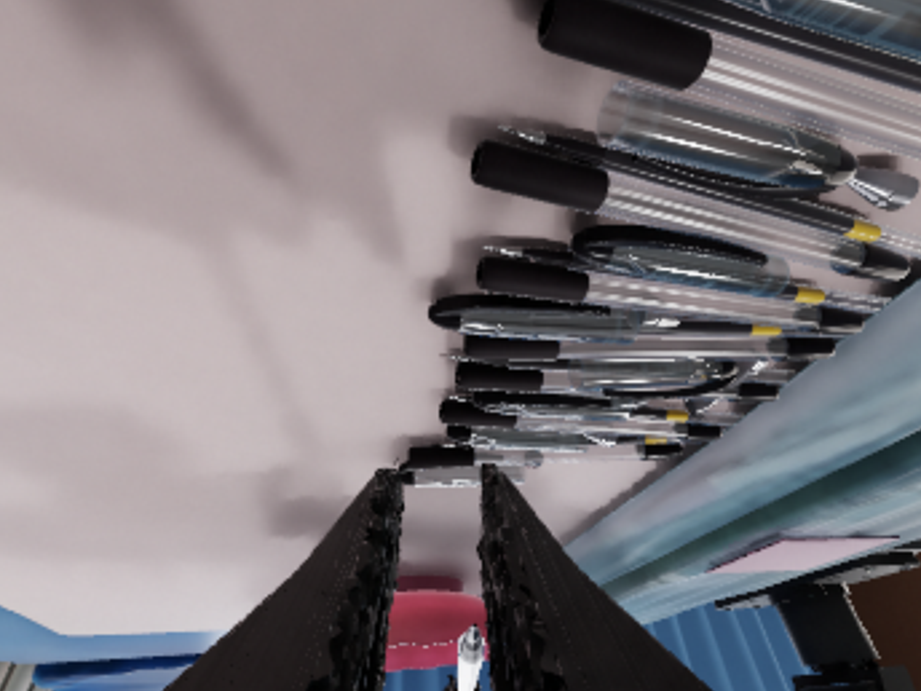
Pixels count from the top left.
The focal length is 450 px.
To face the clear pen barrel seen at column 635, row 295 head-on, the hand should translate 5.3 cm to the right and 2.7 cm up.
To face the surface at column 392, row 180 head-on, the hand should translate 1.0 cm to the left and 5.8 cm up.
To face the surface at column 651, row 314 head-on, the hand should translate 6.1 cm to the right and 1.9 cm up.
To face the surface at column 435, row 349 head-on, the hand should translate 0.2 cm to the left and 0.1 cm up.
